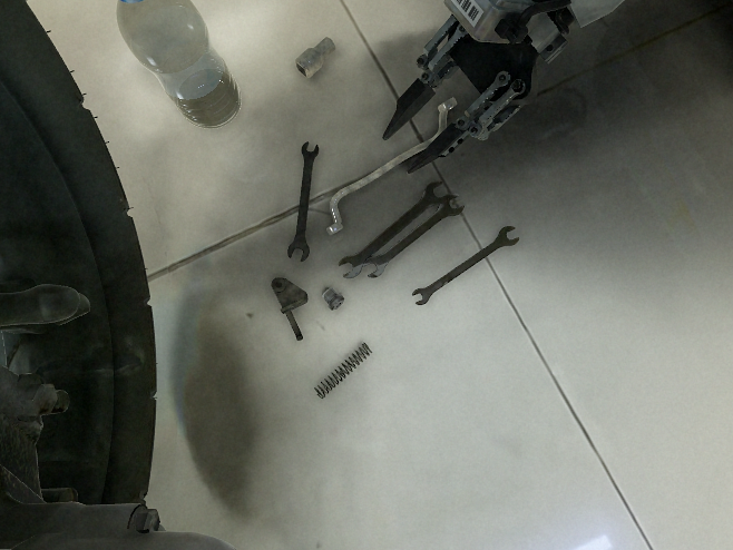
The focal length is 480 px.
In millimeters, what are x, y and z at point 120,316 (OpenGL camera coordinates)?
(-167, -28, -335)

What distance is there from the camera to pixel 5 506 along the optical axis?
14.5 cm

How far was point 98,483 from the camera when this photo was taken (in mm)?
308

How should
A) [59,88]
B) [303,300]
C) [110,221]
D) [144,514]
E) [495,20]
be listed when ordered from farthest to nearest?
[303,300], [110,221], [495,20], [59,88], [144,514]

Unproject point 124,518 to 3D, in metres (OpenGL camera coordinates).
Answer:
(-0.069, -0.070, -0.140)

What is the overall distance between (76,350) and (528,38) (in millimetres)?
355

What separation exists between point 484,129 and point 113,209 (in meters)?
0.278

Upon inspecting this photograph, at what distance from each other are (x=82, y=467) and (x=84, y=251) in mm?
135

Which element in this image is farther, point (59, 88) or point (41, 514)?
point (59, 88)

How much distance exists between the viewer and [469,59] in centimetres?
37.5

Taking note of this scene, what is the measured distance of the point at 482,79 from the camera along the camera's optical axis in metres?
0.372

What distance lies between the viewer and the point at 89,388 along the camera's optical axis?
0.316 metres

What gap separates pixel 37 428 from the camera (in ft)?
0.586

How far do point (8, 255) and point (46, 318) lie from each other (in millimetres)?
94

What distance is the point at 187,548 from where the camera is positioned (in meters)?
0.128

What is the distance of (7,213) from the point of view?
0.905 ft

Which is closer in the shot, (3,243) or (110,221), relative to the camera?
(3,243)
